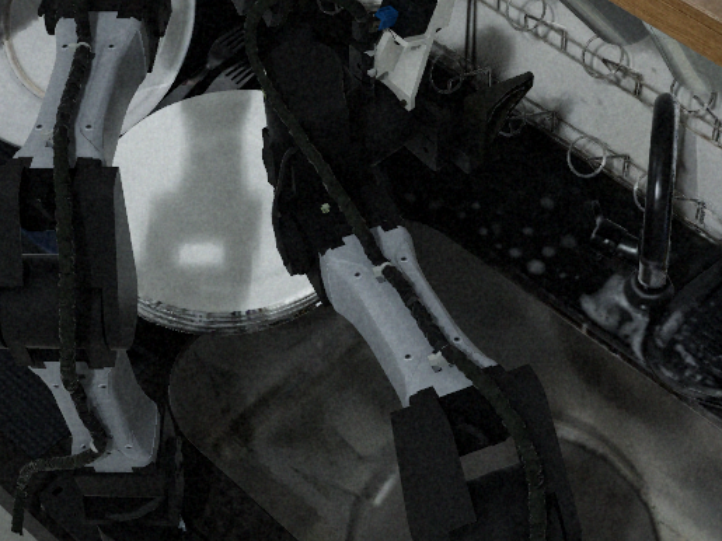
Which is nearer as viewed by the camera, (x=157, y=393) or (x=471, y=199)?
(x=157, y=393)

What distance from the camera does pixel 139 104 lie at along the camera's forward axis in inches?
65.58

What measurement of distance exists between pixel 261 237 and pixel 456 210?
198 mm

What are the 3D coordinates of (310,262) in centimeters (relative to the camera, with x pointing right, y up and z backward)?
(-3.5, 0.5, -114.7)

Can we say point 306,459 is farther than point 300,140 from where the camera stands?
Yes

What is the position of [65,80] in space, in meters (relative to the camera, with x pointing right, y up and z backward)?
(-0.201, 0.129, -1.113)

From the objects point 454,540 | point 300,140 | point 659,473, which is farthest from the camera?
point 659,473

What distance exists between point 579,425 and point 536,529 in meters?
0.658

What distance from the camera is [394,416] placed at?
97.3cm

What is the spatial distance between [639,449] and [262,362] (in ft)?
1.247

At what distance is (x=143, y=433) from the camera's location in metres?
1.245

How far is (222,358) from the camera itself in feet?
5.231

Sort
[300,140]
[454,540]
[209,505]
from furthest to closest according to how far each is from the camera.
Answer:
[209,505] → [300,140] → [454,540]

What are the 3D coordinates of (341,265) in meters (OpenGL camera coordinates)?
(-0.013, 0.003, -1.100)

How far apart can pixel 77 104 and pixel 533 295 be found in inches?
23.41

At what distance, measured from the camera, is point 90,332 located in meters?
1.057

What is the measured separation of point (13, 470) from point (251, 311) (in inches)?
9.85

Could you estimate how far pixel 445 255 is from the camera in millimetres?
1627

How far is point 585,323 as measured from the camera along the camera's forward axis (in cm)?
152.1

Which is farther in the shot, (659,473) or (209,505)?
(659,473)

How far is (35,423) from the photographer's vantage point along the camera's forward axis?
4.834ft

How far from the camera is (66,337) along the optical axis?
102.3 centimetres

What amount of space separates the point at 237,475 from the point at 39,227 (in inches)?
23.55
